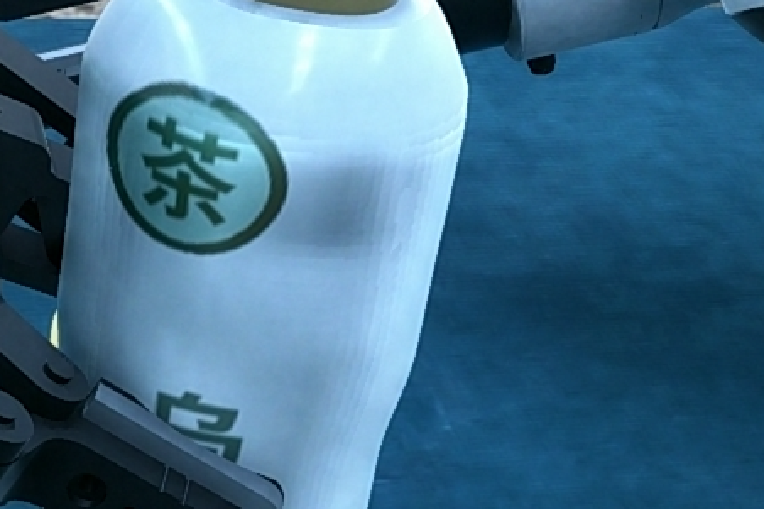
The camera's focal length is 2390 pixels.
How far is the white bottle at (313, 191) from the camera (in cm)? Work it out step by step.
Actual size ~ 6.0 cm
Edges: (74, 147), (444, 216)
Size in the image = sqrt((444 - 74)**2 + (216 - 147)**2) = 376 px
Distance from the camera = focal length * actual size / size in the image = 2390 * 6.0 / 376 = 38.1 cm
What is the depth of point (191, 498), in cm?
38.3
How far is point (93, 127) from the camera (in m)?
0.380
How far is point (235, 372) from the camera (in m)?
0.382
